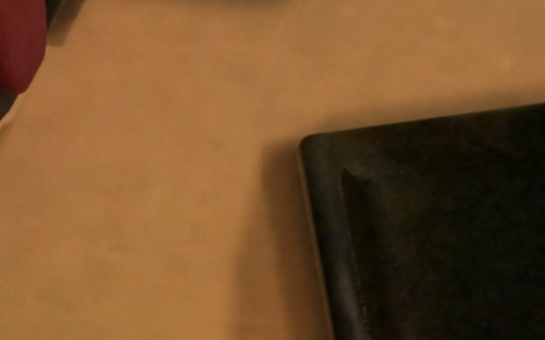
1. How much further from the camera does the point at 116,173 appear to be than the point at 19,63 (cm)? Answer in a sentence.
The point at 116,173 is farther by 17.6 cm.
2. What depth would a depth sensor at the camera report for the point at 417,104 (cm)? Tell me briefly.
Close to 31.3 cm.
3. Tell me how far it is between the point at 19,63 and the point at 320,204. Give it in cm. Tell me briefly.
Looks like 15.8 cm.
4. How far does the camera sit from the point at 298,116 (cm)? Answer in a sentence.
Its depth is about 31.8 cm.
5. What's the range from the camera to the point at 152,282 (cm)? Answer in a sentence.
That's 30.8 cm.
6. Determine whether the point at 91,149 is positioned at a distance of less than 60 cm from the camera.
yes
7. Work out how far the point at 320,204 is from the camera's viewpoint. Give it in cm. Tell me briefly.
Maybe 29.4 cm.
